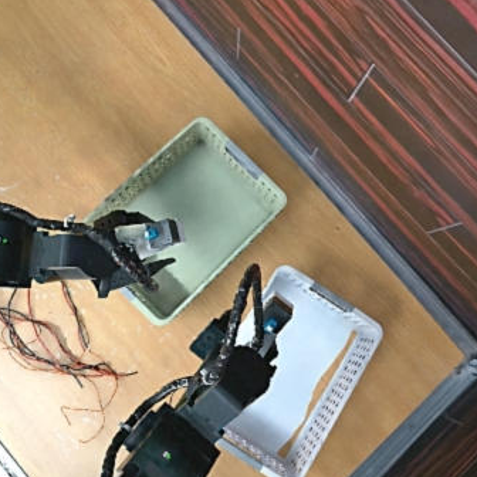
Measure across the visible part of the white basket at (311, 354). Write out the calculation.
Actual size ≈ 29.7 cm
Opposite edges: (241, 459), (333, 293)
Apparent size = √((333 - 241)² + (459 - 293)²) = 190 px
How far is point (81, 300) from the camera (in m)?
0.86
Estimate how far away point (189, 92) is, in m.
0.94
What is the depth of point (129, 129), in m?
0.92
